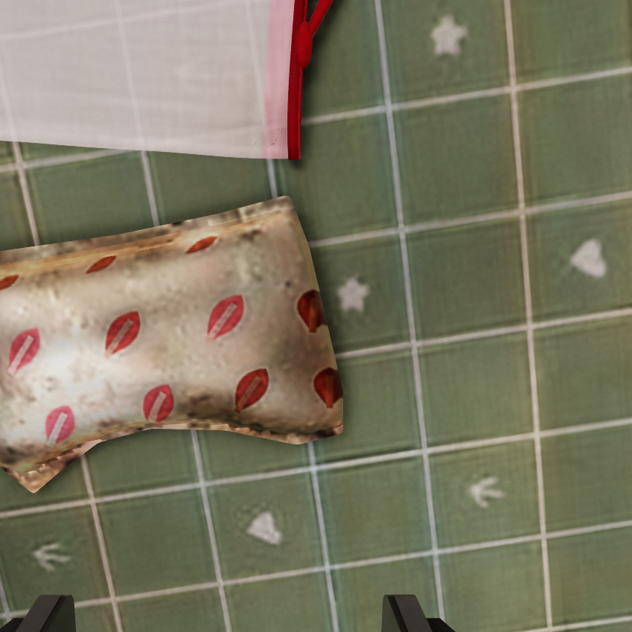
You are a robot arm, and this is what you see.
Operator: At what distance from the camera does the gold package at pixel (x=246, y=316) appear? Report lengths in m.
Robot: approx. 0.223 metres
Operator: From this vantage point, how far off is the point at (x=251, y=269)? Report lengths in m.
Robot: approx. 0.222 metres
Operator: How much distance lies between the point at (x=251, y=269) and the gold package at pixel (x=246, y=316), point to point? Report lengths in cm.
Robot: approx. 1.8 centimetres
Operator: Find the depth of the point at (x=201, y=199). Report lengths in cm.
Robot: approx. 23.8 centimetres
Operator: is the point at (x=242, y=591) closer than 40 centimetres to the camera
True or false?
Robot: true
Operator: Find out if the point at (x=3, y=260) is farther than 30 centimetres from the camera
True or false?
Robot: false
